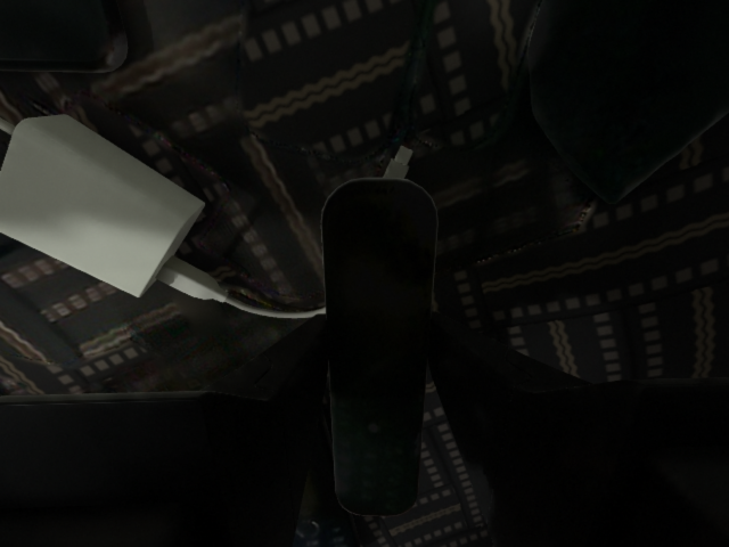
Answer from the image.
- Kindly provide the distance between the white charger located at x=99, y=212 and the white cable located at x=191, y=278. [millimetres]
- Looks like 41 millimetres.
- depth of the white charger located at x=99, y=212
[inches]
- 4.5 inches from the camera.
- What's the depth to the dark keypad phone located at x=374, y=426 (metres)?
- I'd say 0.110 metres.
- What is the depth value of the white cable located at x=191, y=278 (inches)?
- About 5.6 inches from the camera.
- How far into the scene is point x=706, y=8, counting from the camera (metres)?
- Close to 0.096 metres.
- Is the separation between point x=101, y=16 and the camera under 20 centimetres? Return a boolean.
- true
